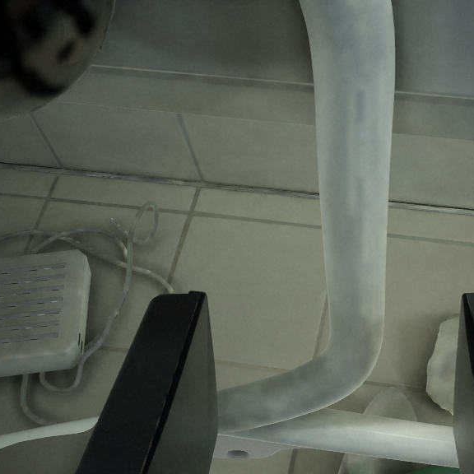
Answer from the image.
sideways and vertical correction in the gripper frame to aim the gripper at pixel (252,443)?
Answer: Shift 1.4 cm to the left and 2.9 cm down.
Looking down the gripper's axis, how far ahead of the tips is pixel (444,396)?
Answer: 36.6 cm from the fingertips.
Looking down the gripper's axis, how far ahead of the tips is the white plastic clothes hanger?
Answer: 1.0 cm from the fingertips.
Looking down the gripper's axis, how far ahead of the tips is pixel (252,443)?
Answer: 2.1 cm from the fingertips.
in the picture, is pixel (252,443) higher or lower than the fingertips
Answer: Pixel (252,443) is lower in the picture.
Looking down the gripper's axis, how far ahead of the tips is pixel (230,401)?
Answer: 1.2 cm from the fingertips.
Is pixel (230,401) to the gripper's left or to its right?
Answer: Going by the photo, left.
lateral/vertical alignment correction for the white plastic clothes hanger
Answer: 0.9 cm to the left and 1.6 cm down.
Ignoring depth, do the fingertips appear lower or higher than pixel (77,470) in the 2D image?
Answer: In the 2D image, the fingertips appear higher than pixel (77,470).
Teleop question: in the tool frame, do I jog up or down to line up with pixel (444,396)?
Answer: To aim directly at pixel (444,396), the end effector must shift, in its own frame, down.
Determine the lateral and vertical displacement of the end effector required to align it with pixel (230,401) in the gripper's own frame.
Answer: The alignment correction needed for pixel (230,401) in gripper coordinates is 1.6 cm to the left and 1.5 cm down.
